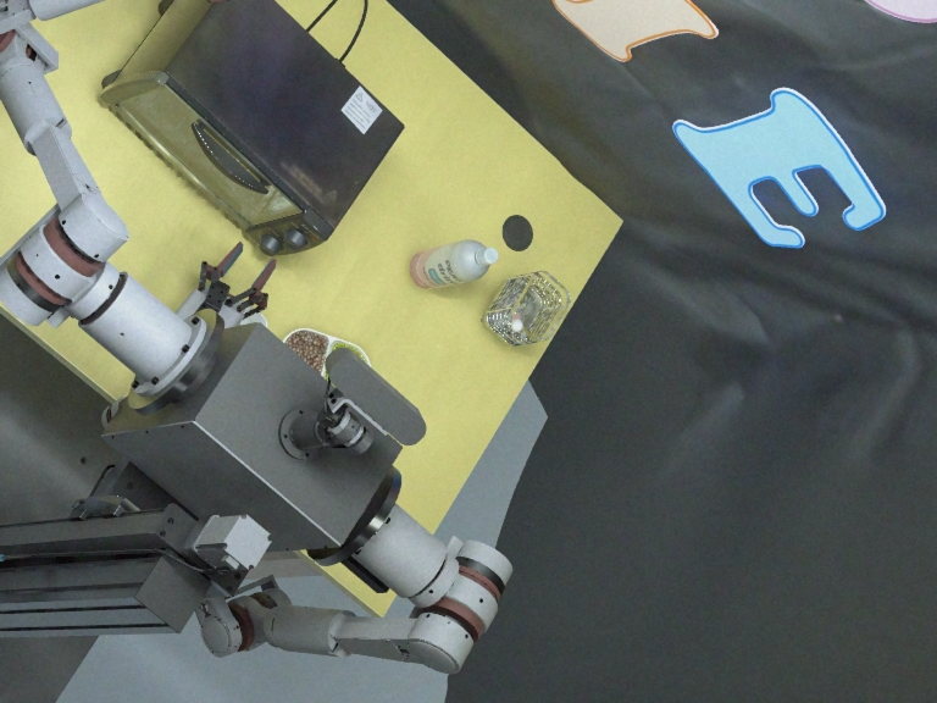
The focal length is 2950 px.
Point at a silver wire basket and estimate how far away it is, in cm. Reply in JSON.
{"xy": [502, 311], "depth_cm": 473.9}
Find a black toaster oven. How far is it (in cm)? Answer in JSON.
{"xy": [276, 128], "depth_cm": 432.4}
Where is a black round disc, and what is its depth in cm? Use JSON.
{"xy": [522, 234], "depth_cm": 479.1}
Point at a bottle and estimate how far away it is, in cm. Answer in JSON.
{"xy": [427, 275], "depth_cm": 462.1}
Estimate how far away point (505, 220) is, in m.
4.78
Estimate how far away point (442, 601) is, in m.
4.02
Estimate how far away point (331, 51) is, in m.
4.63
